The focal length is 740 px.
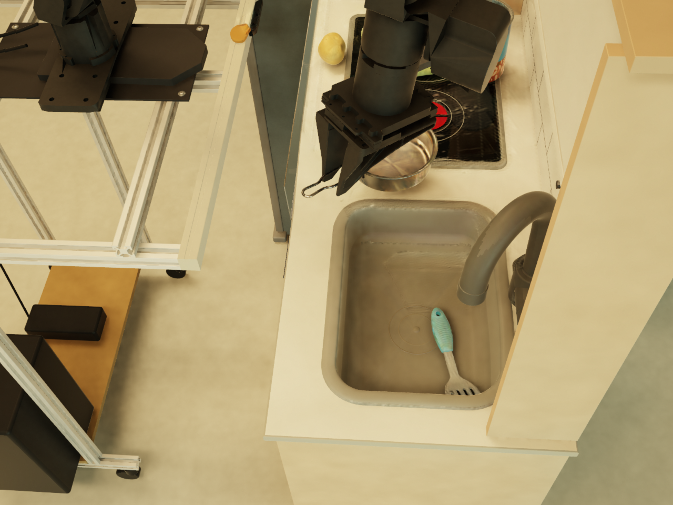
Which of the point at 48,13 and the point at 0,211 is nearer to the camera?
the point at 48,13

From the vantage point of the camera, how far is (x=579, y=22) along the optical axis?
0.423 m

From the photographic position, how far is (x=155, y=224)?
1.693m

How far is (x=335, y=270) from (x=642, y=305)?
13.96 inches

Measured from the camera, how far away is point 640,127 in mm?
349

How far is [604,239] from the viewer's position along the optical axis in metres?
0.420

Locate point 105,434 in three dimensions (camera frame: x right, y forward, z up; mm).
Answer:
(-436, 1398, -345)

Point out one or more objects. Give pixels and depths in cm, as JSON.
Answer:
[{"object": "yellow potato", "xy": [333, 42], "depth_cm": 93.8}, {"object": "spatula", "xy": [442, 326], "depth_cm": 79.2}]

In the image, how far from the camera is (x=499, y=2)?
891mm

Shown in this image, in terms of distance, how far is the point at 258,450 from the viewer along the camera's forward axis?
1.368m

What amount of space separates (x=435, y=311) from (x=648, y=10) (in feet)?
1.683

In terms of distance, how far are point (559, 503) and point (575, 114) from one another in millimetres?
1038

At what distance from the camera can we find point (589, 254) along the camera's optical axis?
43.2 cm

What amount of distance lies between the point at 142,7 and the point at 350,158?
1.649ft

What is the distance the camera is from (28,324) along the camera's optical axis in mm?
1403

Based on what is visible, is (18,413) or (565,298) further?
(18,413)

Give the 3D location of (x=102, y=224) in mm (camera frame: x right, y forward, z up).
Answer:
(-539, 1700, 65)
